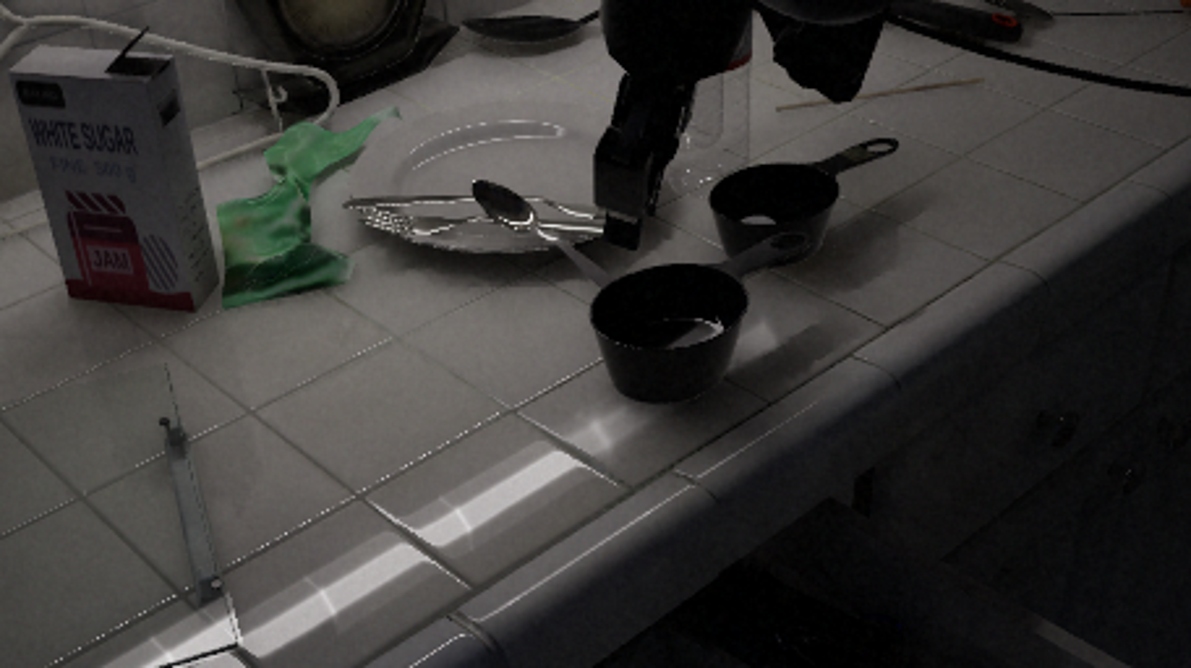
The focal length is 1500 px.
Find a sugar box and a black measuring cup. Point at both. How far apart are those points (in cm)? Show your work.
Sugar box: pixel (142, 243), depth ≈ 97.5 cm
Black measuring cup: pixel (688, 337), depth ≈ 91.7 cm
Gap across the image ≈ 35.5 cm
Depth gap = 97.5 - 91.7 = 5.8 cm
Distance = √(gap across the image² + depth gap²) = √(35.5² + 5.8²) = 36.0 cm
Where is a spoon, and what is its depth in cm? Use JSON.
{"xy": [510, 210], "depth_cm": 102.0}
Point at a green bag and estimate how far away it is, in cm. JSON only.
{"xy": [293, 262], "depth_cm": 102.2}
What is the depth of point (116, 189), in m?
0.95
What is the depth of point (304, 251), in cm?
102.2
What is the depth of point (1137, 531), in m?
1.34
